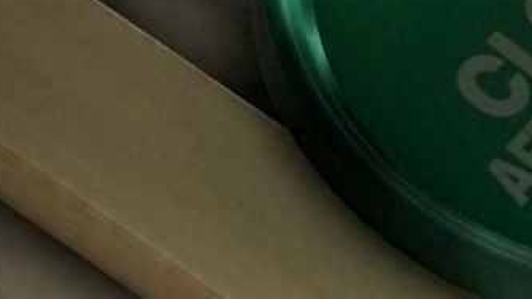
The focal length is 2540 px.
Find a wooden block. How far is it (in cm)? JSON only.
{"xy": [15, 102], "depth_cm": 31.1}
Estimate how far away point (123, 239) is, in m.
0.307
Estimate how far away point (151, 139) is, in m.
0.312
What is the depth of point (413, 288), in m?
0.309
